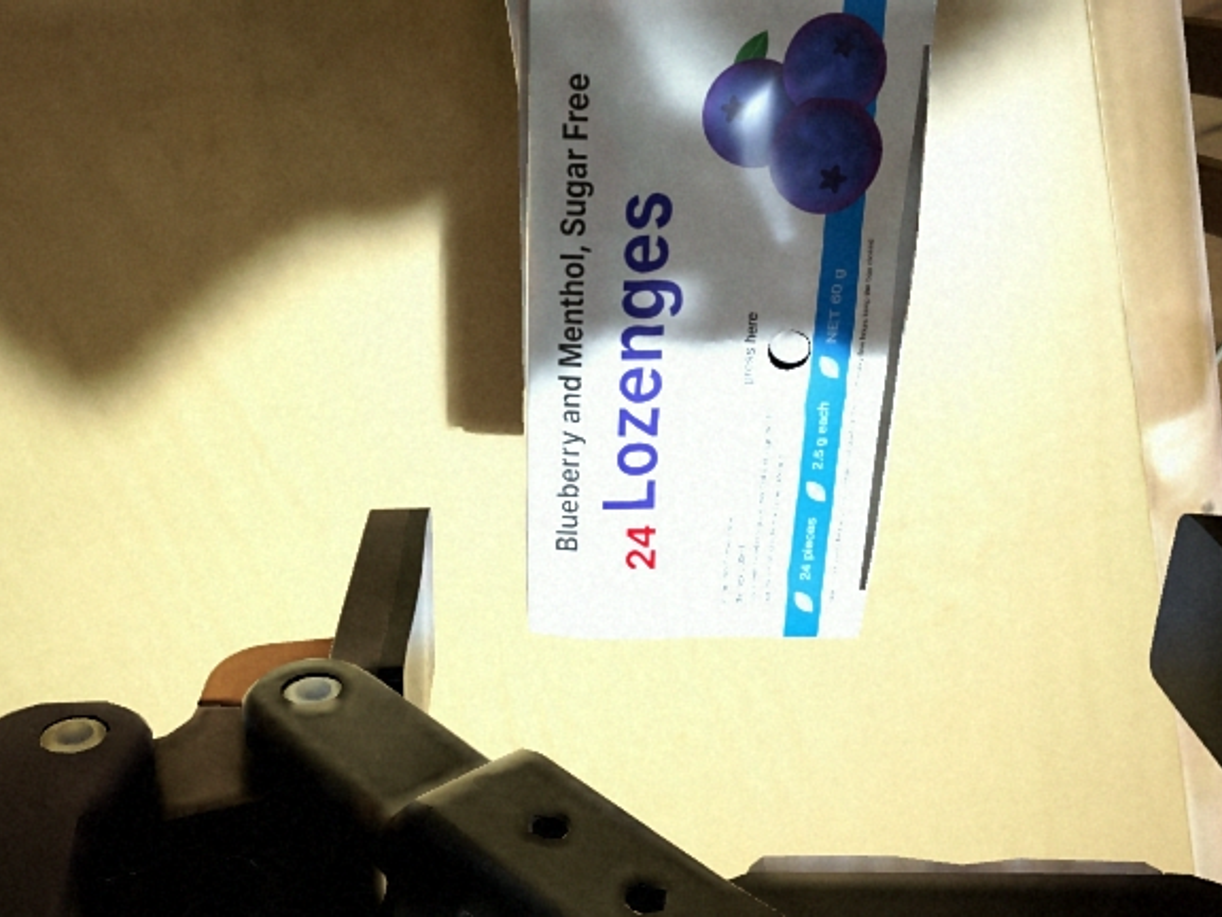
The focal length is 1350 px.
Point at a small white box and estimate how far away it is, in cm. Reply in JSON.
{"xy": [741, 202], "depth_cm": 22.4}
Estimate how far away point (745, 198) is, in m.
0.22
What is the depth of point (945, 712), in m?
0.37
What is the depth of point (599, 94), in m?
0.22
